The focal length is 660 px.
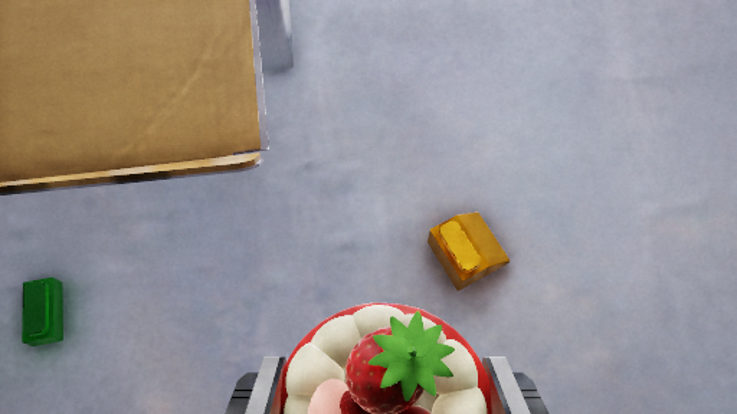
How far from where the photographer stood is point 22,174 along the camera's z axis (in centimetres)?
21.3

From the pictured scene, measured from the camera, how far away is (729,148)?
372 millimetres

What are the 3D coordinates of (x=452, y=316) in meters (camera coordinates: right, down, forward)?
(0.043, 0.056, 0.337)

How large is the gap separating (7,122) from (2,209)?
0.564 ft

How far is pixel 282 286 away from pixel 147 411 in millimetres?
89

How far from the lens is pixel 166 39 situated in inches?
8.72

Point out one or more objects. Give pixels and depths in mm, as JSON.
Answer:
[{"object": "green toy block", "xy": [39, 324], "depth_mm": 324}, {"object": "yellow toy block", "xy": [475, 249], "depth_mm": 331}]

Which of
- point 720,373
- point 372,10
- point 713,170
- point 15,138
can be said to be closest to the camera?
point 15,138

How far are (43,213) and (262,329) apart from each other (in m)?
0.14

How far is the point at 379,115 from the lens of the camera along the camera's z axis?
1.253ft

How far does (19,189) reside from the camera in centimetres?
19.6

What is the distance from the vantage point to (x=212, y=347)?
13.11 inches

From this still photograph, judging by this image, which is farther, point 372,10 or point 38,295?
point 372,10

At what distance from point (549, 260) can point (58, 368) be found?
0.843 ft

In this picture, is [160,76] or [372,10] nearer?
[160,76]

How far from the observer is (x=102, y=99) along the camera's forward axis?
217mm

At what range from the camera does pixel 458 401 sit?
183 mm

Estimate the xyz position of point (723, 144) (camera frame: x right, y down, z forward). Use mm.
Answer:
(201, -35, 373)
